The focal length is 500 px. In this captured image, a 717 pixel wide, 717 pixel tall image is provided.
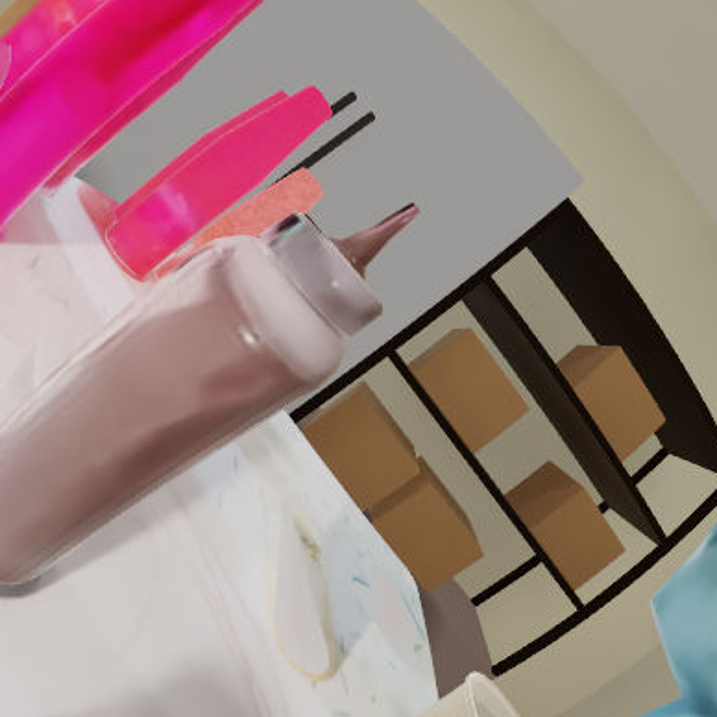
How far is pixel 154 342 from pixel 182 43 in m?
0.253

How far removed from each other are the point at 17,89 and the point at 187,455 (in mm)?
286

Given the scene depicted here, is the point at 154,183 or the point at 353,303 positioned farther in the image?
the point at 154,183

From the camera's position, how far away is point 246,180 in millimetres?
514

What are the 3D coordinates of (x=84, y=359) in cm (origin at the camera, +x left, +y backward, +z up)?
(8.6, -14.1, -0.3)

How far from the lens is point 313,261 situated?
0.449 feet

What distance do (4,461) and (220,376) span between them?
0.089 m

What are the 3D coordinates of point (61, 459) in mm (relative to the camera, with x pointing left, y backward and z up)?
(94, -139, -36)

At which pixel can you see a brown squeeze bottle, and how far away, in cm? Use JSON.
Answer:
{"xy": [45, 481], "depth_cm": 14.0}

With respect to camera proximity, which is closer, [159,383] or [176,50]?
[159,383]

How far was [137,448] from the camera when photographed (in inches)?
5.63

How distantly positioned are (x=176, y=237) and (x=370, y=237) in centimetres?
43.7

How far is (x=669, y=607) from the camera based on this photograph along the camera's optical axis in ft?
0.566

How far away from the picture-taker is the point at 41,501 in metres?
0.142

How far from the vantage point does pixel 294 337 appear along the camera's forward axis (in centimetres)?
13.8

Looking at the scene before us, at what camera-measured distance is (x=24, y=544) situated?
148 mm

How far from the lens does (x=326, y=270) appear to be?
13.8 centimetres

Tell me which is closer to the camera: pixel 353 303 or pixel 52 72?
pixel 353 303
